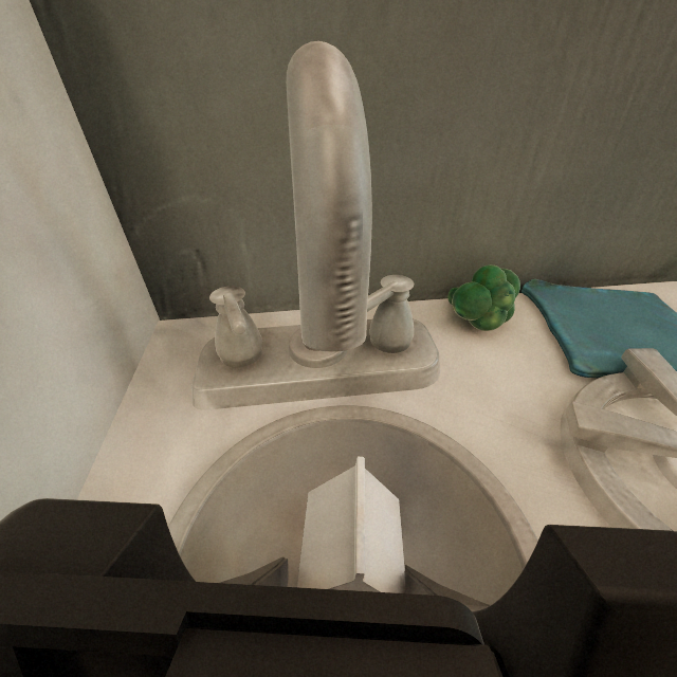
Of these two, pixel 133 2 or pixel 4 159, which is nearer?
pixel 4 159

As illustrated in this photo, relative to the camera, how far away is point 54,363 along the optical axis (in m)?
0.156

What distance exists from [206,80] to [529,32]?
17.6 centimetres

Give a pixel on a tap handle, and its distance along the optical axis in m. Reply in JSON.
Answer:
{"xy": [392, 326], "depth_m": 0.209}

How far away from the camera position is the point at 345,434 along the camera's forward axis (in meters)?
0.201

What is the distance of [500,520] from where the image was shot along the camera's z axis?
0.156m

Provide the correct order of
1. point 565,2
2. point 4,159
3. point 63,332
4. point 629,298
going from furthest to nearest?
point 629,298
point 565,2
point 63,332
point 4,159

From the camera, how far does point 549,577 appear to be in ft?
0.150

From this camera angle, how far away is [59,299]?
16.3 centimetres

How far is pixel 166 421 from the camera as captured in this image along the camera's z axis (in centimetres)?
19.8

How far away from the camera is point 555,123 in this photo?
0.727ft

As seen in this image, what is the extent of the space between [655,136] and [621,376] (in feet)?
0.539

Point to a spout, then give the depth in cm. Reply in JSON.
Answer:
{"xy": [323, 188], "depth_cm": 8.1}

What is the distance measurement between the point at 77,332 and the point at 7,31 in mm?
127

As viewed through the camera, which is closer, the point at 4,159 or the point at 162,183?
the point at 4,159

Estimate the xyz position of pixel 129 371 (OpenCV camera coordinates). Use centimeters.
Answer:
(-13.1, 2.1, 22.1)

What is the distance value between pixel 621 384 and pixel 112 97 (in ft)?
1.069

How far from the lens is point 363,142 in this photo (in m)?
0.084

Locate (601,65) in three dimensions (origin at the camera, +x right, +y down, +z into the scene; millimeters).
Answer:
(153, -159, 205)
